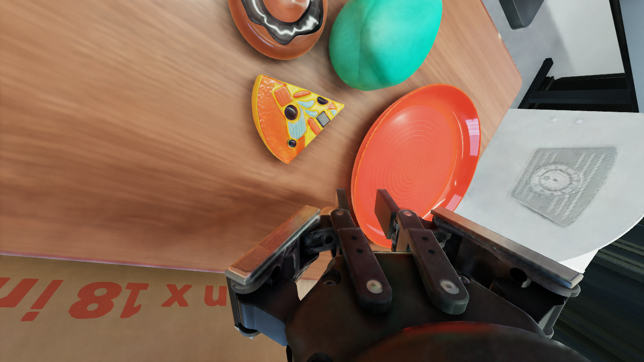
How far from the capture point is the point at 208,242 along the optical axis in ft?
0.577

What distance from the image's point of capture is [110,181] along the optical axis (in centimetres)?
13.6

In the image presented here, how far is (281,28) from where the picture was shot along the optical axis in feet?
0.414

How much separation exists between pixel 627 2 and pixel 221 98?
2.589 ft

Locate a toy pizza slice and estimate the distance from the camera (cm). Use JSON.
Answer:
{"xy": [290, 119], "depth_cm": 15.6}

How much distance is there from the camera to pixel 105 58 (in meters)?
0.118

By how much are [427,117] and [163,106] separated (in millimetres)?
238

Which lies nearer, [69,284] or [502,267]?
[502,267]

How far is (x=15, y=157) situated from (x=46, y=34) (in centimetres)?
6.7

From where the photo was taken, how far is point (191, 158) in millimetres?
151

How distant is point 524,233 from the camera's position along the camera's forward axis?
0.374 m

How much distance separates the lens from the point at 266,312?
0.077 m

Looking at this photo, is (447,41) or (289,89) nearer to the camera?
(289,89)

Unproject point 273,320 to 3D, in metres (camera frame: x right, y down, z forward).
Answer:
(-0.017, 0.049, 0.076)

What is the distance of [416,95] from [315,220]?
0.172 m

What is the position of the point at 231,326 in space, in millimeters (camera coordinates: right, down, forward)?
(-76, 122, 180)

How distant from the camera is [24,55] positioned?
105 millimetres

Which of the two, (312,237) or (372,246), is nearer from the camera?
(312,237)
